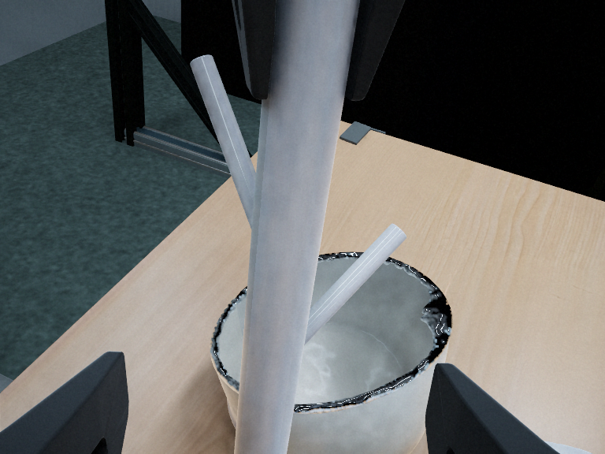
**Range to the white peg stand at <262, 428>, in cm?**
Approx. 23.1 cm.

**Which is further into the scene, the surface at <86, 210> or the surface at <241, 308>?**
The surface at <86, 210>.

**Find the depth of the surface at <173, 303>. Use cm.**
Approx. 46.6 cm.

